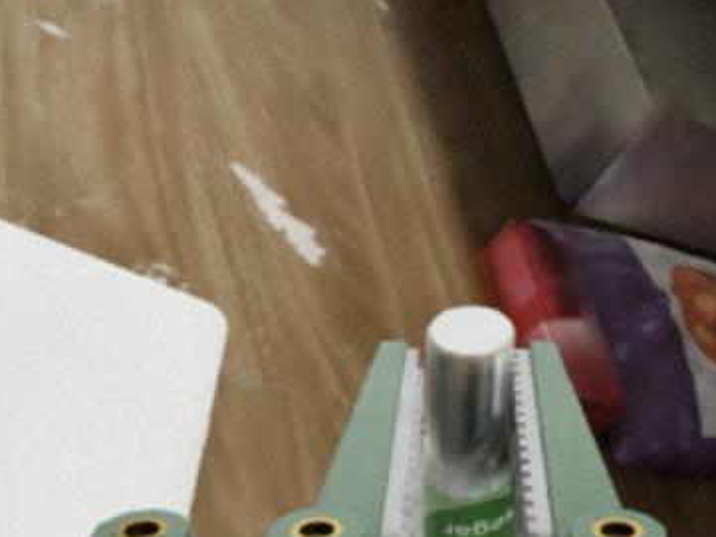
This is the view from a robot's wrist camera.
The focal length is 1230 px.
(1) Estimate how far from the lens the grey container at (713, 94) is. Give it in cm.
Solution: It's about 58.0 cm away.
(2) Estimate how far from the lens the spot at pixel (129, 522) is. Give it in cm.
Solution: It's about 14.3 cm away.
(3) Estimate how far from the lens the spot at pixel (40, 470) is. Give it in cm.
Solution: It's about 31.0 cm away.
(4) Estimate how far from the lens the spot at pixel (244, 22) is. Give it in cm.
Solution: It's about 55.5 cm away.
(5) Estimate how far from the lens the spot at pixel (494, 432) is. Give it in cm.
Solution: It's about 21.3 cm away.
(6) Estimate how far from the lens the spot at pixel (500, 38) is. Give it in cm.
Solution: It's about 66.5 cm away.
